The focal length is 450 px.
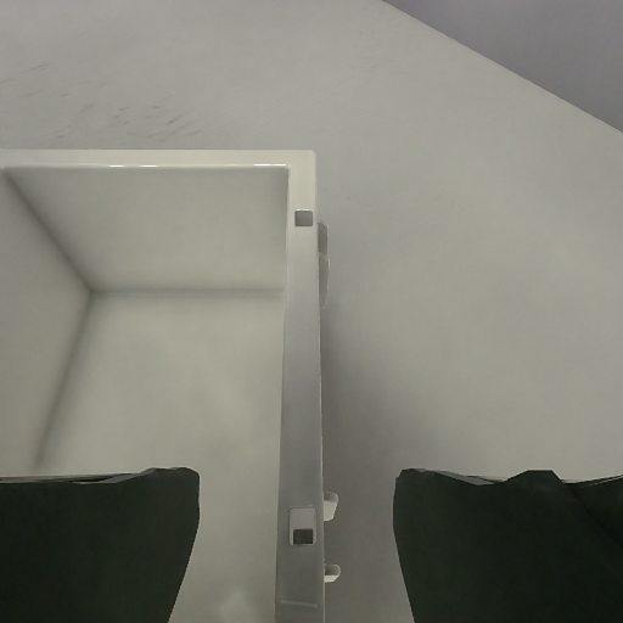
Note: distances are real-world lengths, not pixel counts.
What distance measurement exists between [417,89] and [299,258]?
0.811 ft

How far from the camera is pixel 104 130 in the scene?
0.959ft

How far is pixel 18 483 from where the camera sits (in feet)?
0.130

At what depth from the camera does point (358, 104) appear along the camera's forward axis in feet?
1.013

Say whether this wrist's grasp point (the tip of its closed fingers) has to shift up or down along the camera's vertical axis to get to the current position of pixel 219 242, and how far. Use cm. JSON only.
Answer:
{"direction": "up", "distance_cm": 6.2}

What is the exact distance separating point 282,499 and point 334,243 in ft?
0.537

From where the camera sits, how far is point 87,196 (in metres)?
0.167

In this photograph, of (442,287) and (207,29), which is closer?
(442,287)

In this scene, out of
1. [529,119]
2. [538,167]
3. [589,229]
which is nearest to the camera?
[589,229]

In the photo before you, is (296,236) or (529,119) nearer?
(296,236)

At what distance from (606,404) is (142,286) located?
21.5 cm

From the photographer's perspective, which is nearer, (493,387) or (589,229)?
(493,387)

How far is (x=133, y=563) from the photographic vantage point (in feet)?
0.213

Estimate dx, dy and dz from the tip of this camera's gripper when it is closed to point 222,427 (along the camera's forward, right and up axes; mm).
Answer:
(86, -33, -15)

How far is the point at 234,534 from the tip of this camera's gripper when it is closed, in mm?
84

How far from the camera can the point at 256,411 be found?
0.187 m

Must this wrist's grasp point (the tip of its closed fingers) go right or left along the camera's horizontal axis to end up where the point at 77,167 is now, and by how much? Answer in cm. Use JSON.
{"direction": "left", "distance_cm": 7.8}

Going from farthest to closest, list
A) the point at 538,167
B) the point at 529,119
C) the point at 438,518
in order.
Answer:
the point at 529,119 → the point at 538,167 → the point at 438,518

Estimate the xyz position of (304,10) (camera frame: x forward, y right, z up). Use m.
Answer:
(0.382, -0.006, 0.258)

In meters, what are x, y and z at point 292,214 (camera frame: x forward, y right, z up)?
(0.143, -0.006, 0.031)

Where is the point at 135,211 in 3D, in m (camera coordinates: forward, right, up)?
(0.173, -0.068, 0.039)

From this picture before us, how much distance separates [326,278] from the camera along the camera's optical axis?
154mm

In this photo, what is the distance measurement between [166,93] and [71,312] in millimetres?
194

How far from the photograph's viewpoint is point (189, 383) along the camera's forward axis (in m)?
0.193

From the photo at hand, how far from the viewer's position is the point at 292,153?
159 mm

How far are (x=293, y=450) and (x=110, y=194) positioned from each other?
122 millimetres

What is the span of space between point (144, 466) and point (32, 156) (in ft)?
0.398
